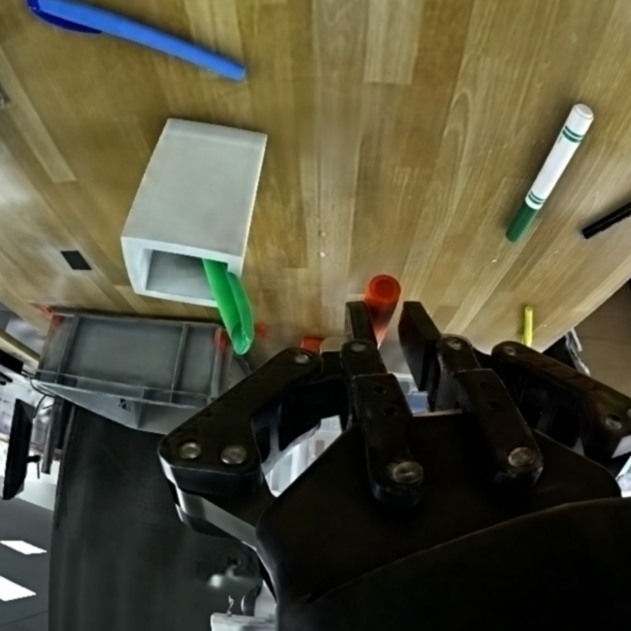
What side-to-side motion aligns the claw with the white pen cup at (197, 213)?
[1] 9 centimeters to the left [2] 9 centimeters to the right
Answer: [1] 9 centimeters to the left
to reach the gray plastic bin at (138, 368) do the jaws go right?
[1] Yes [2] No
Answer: [2] No
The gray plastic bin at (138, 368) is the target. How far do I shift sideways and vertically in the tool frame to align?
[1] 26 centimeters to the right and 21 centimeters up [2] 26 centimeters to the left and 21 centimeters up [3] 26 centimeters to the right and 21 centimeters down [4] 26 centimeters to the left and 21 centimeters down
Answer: [4] 26 centimeters to the left and 21 centimeters down
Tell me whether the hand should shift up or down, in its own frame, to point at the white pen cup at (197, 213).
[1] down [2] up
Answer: [2] up
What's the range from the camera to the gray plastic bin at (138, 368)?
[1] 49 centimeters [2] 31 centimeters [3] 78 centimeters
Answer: [1] 49 centimeters
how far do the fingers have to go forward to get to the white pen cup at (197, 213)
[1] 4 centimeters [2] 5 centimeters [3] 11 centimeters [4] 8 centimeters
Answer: [2] 5 centimeters
